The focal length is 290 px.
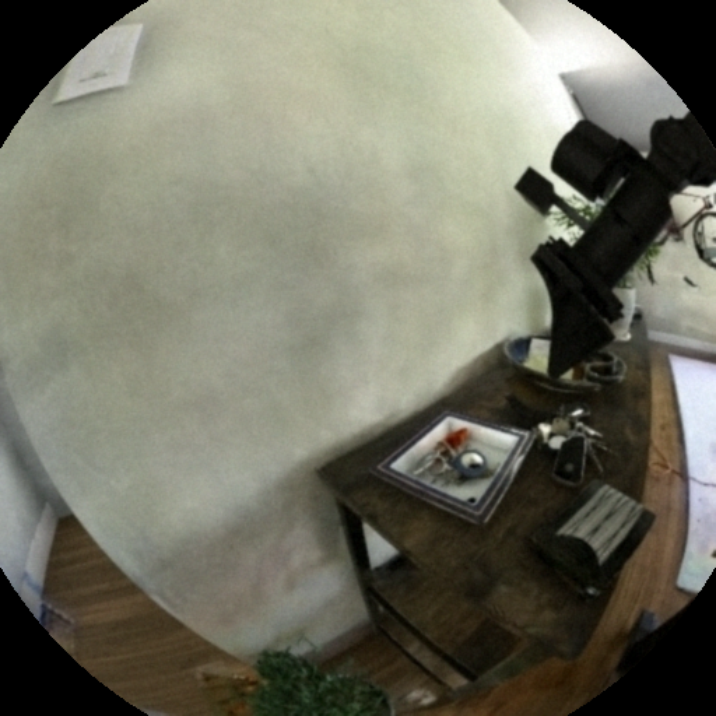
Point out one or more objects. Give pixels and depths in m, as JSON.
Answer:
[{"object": "bushy green plant", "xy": [308, 669], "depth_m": 0.287}, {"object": "round blue key fob", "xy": [473, 464], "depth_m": 0.286}, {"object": "square tray", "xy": [491, 434], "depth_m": 0.333}, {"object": "oval ceramic bowl", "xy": [596, 376], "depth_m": 0.353}, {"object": "black wallet", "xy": [589, 526], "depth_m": 0.160}, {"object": "keys", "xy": [575, 409], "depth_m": 0.346}]

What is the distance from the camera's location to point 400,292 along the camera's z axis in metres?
0.38

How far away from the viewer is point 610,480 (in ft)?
0.71

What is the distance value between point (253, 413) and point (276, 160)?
0.28 meters

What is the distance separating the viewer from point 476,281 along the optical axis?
0.49 meters

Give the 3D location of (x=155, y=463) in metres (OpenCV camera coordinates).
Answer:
(-0.215, 0.113, 0.237)

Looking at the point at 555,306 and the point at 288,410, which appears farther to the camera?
the point at 288,410

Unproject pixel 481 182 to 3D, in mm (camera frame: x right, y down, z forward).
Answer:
(249, -353, 462)

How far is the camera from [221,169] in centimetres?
21.9

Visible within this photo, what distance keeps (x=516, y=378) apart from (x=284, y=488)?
1.534 feet

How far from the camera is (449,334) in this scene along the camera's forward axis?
0.47m

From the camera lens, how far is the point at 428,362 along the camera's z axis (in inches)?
17.51

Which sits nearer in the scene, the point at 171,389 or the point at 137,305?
the point at 137,305

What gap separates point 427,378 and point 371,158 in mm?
339

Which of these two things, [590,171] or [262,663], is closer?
[590,171]

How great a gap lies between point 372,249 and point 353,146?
143mm

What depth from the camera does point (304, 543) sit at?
370 mm

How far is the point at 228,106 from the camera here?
199 millimetres
